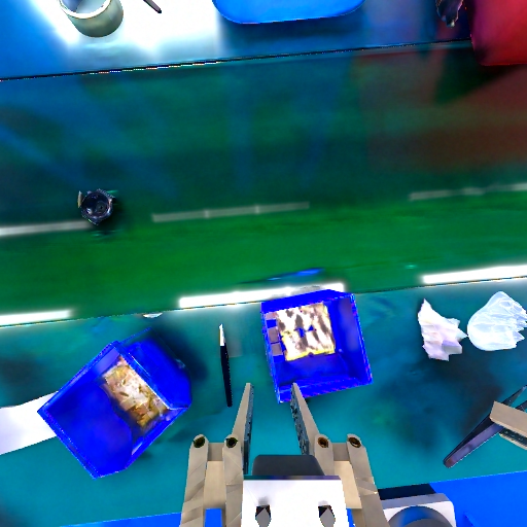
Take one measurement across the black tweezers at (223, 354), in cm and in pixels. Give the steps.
Physical span ~ 12.0 cm
Edge pixels: (220, 326), (230, 407)
Span in pixels = sqrt((230 - 220)**2 + (407 - 326)**2) = 82 px
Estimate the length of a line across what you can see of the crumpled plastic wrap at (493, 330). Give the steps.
Physical span ~ 8.4 cm
Edge pixels: (477, 347), (519, 305)
Span in pixels = sqrt((519 - 477)**2 + (347 - 305)**2) = 59 px
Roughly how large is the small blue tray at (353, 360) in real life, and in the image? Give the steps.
Physical span ~ 11.4 cm
Edge pixels: (265, 353), (362, 333)
Span in pixels = sqrt((362 - 265)**2 + (353 - 333)**2) = 99 px
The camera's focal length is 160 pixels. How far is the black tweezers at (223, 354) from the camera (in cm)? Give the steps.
Depth = focal length * physical span / span in pixels = 160 * 12.0 / 82 = 23.4 cm
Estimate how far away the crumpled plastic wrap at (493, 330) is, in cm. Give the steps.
Depth = focal length * physical span / span in pixels = 160 * 8.4 / 59 = 22.8 cm
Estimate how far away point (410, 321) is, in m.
0.242
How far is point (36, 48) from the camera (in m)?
0.257
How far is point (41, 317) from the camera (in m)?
0.235
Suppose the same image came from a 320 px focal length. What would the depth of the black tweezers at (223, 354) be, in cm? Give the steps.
Depth = focal length * physical span / span in pixels = 320 * 12.0 / 82 = 46.8 cm
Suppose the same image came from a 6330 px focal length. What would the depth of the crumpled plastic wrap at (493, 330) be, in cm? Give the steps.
Depth = focal length * physical span / span in pixels = 6330 * 8.4 / 59 = 901.2 cm
